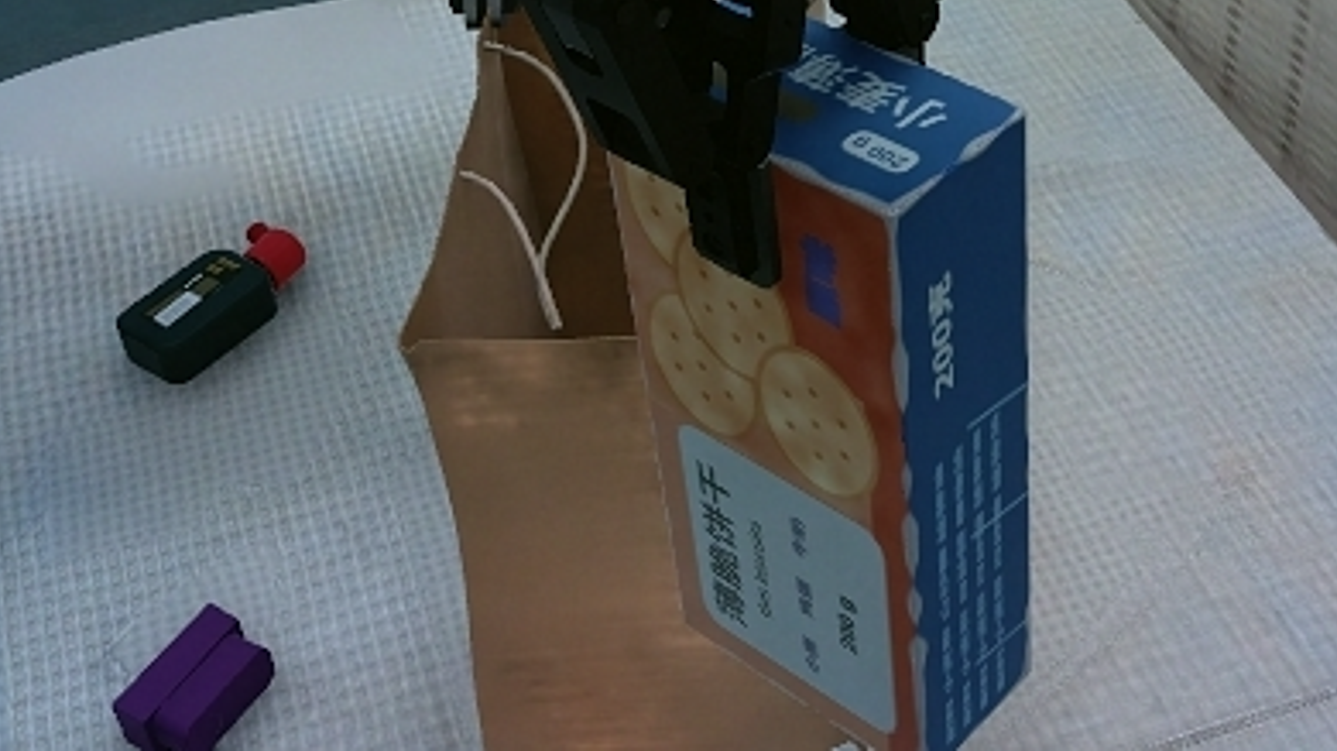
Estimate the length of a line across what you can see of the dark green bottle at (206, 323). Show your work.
Physical size: about 5.2 cm
Opposite edges: (171, 277), (227, 352)
Size in pixels = sqrt((227 - 171)^2 + (352 - 277)^2) = 94 px
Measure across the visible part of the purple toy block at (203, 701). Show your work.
Physical size: about 4.4 cm
Opposite edges: (158, 658), (230, 726)
Size in pixels = sqrt((230 - 158)^2 + (726 - 658)^2) = 99 px
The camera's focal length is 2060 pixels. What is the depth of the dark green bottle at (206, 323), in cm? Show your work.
Distance = focal length * physical size / size in pixels = 2060 * 5.2 / 94 = 114.0 cm
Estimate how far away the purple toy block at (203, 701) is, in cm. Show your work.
Distance = focal length * physical size / size in pixels = 2060 * 4.4 / 99 = 91.6 cm
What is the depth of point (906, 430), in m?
0.476
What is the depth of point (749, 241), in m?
0.468
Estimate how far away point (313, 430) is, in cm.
105.1
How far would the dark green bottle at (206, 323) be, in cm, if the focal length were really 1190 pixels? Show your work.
Distance = focal length * physical size / size in pixels = 1190 * 5.2 / 94 = 65.8 cm
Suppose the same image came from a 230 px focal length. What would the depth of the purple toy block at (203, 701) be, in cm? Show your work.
Distance = focal length * physical size / size in pixels = 230 * 4.4 / 99 = 10.2 cm
